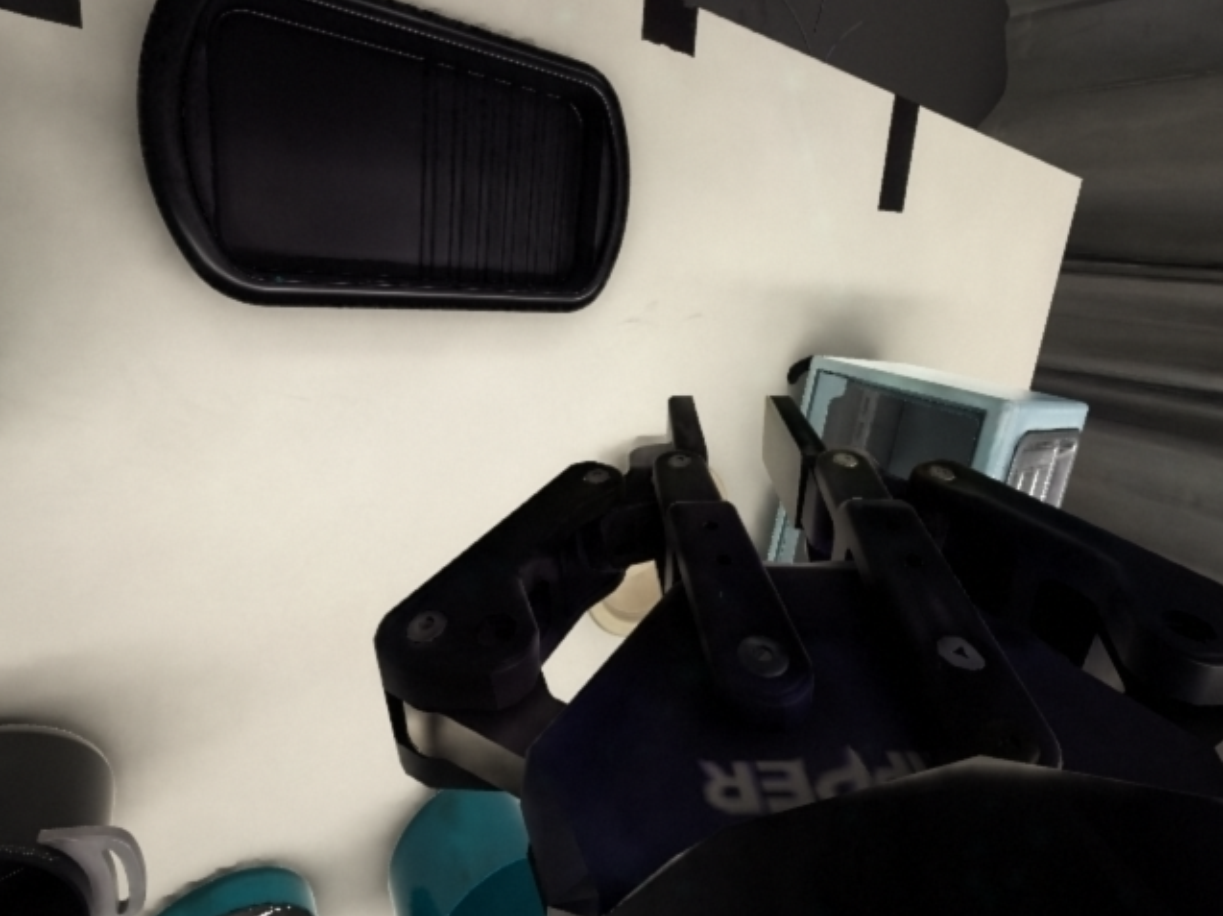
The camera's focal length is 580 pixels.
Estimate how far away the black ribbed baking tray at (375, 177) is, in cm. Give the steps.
Real size ≈ 15.9 cm
Opposite edges: (328, 307), (425, 10)
Apparent size = √((425 − 328)² + (307 − 10)²) = 312 px
Distance = focal length × real size / apparent size = 580 × 15.9 / 312 = 29.6 cm
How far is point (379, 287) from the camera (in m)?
0.31
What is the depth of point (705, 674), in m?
0.08
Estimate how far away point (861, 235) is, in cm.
60.4
